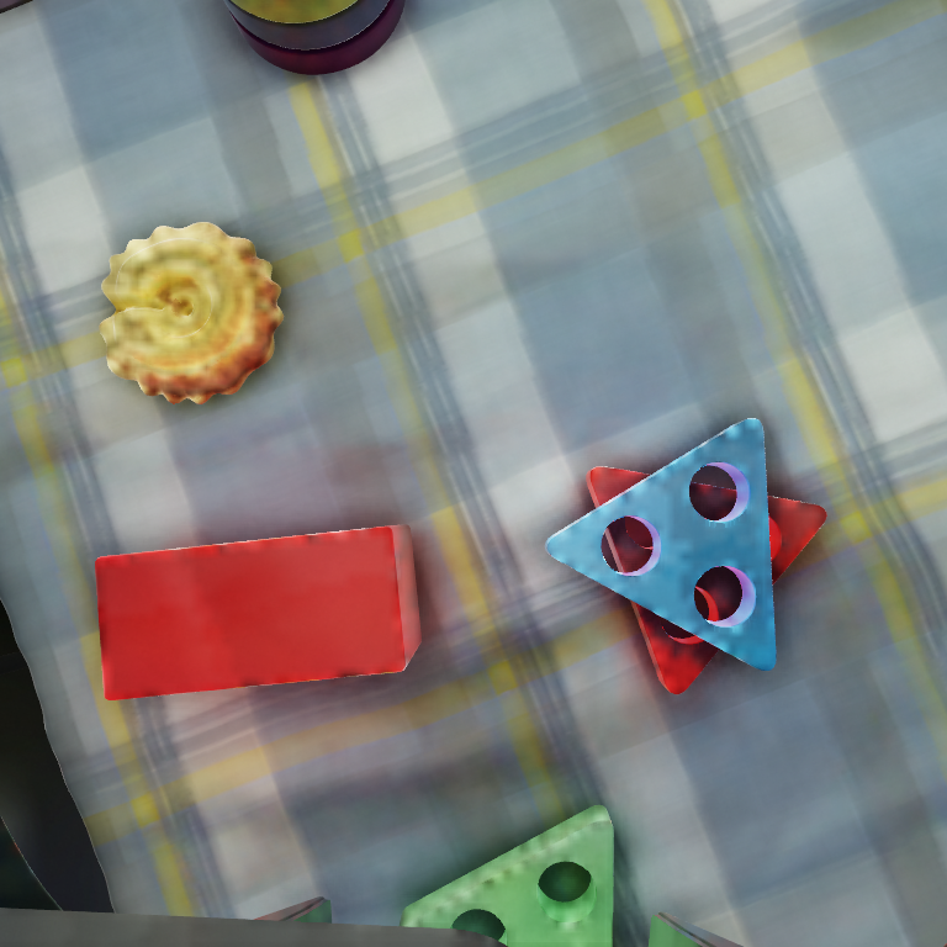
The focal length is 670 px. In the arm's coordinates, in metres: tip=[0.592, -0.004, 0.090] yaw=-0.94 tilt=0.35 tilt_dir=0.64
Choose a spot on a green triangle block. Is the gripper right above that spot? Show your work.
Green triangle block: pixel (487, 888)
Going straight down, the gripper lands at: (489, 905)
Offset right in the picture ≈ -0.001 m
Offset up in the picture ≈ 0.003 m
Picture right, in the arm's axes = (cos(yaw), sin(yaw)) = (cos(-0.94), sin(-0.94)) = (0.590, -0.808)
Picture up, in the arm's axes = (-sin(yaw), cos(yaw)) = (0.808, 0.590)
Move = offset right · picture right + offset up · picture up = -0.001 · (0.590, -0.808) + 0.003 · (0.808, 0.590) = (0.002, 0.003) m
Target = tip + move = (0.592, -0.004) + (0.002, 0.003) = (0.594, -0.001) m
Distance to move = √(0.002² + 0.003²) = 0.004 m
Lined up (within 0.02 m)? 0.004 < 0.02, so yes
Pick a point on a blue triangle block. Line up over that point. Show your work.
Blue triangle block: pixel (672, 508)
Going straight down, the gripper lands at: (489, 905)
Offset right in the picture ≈ 0.036 m
Offset up in the picture ≈ 0.086 m
Picture right, in the arm's axes = (cos(yaw), sin(yaw)) = (cos(-0.94), sin(-0.94)) = (0.590, -0.808)
Picture up, in the arm's axes = (-sin(yaw), cos(yaw)) = (0.808, 0.590)
Move = offset right · picture right + offset up · picture up = 0.036 · (0.590, -0.808) + 0.086 · (0.808, 0.590) = (0.091, 0.022) m
Target = tip + move = (0.592, -0.004) + (0.091, 0.022) = (0.683, 0.018) m
Distance to move = √(0.091² + 0.022²) = 0.094 m
Lined up already (within 0.02 m)? 0.094 ≥ 0.02, so no
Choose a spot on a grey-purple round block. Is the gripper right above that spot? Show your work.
Grey-purple round block: pixel (364, 10)
Going straight down, the gripper lands at: (489, 905)
Offset right in the picture ≈ -0.034 m
Offset up in the picture ≈ 0.198 m
Picture right, in the arm's axes = (cos(yaw), sin(yaw)) = (cos(-0.94), sin(-0.94)) = (0.590, -0.808)
Picture up, in the arm's axes = (-sin(yaw), cos(yaw)) = (0.808, 0.590)
Move = offset right · picture right + offset up · picture up = -0.034 · (0.590, -0.808) + 0.198 · (0.808, 0.590) = (0.140, 0.144) m
Target = tip + move = (0.592, -0.004) + (0.140, 0.144) = (0.732, 0.140) m
Distance to move = √(0.140² + 0.144²) = 0.201 m
Lined up (within 0.02 m)? 0.201 ≥ 0.02, so no
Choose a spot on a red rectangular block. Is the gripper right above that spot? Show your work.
Red rectangular block: pixel (169, 614)
Going straight down, the gripper lands at: (489, 905)
Offset right in the picture ≈ -0.064 m
Offset up in the picture ≈ 0.063 m
Picture right, in the arm's axes = (cos(yaw), sin(yaw)) = (cos(-0.94), sin(-0.94)) = (0.590, -0.808)
Picture up, in the arm's axes = (-sin(yaw), cos(yaw)) = (0.808, 0.590)
Move = offset right · picture right + offset up · picture up = -0.064 · (0.590, -0.808) + 0.063 · (0.808, 0.590) = (0.013, 0.089) m
Target = tip + move = (0.592, -0.004) + (0.013, 0.089) = (0.605, 0.085) m
Distance to move = √(0.013² + 0.089²) = 0.090 m
Lined up (within 0.02 m)? 0.090 ≥ 0.02, so no
